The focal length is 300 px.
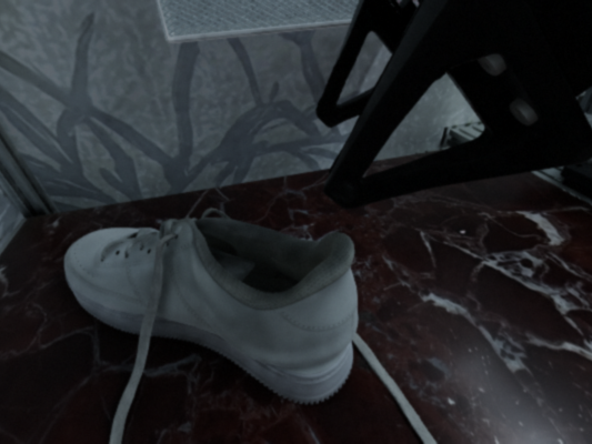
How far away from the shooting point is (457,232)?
13.79 inches

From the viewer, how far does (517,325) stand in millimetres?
254

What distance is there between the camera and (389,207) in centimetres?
39.6

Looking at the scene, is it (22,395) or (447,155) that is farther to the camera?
(22,395)

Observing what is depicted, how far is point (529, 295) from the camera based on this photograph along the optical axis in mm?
277

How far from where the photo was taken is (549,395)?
21.1 cm

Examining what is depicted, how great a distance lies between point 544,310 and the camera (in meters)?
0.264

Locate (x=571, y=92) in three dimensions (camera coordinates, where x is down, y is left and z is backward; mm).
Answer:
(-34, -72, -80)

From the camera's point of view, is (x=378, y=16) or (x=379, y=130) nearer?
(x=379, y=130)

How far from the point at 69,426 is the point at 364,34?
0.316 meters

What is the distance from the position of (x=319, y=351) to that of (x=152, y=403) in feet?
0.437

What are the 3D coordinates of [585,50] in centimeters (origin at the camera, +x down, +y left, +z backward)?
(-5.1, -8.7, -9.2)

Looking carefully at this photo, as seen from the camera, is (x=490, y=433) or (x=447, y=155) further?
(x=490, y=433)

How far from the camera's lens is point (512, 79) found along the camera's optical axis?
8.3 centimetres

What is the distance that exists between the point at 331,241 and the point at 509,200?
1.105 ft

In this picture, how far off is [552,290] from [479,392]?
0.452 ft

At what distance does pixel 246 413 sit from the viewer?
20.8 cm

